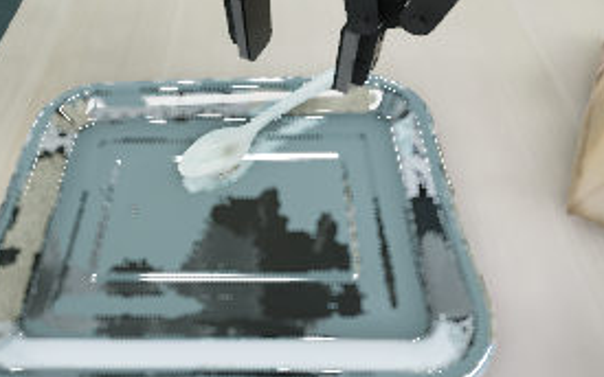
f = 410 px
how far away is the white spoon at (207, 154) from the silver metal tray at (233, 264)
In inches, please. 2.9
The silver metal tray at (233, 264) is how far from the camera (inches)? 9.1
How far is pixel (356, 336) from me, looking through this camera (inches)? 8.5
